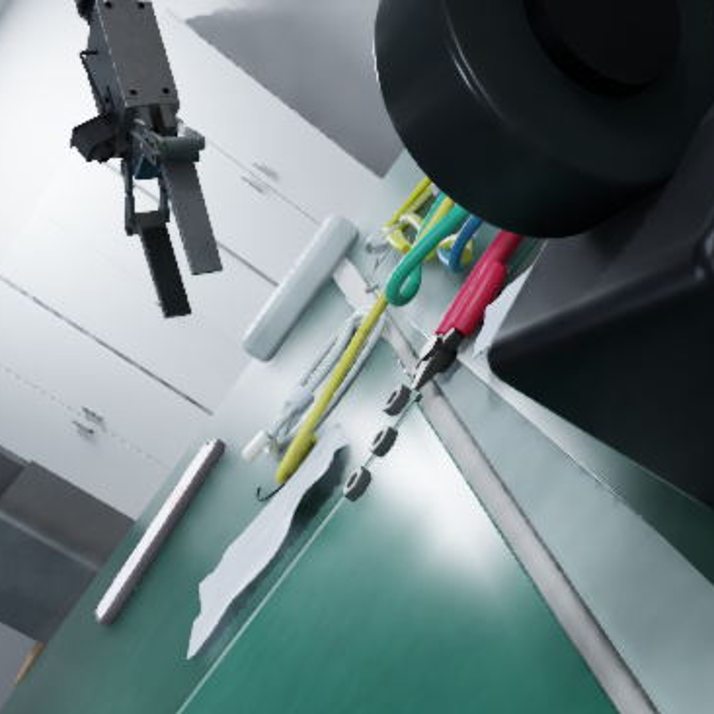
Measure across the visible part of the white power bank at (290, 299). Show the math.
Real span ≈ 14.8 cm
Edges: (251, 355), (348, 220)
Span in pixels = √((348 - 251)² + (355 - 220)²) = 166 px
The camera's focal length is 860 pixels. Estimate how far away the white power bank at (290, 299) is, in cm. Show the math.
Distance = focal length · real span / span in pixels = 860 · 14.8 / 166 = 76.7 cm
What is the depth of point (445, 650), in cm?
19.7
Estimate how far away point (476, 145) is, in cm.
10.1
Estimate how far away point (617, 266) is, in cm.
10.4
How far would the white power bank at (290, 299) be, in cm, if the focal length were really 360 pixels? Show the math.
Distance = focal length · real span / span in pixels = 360 · 14.8 / 166 = 32.1 cm
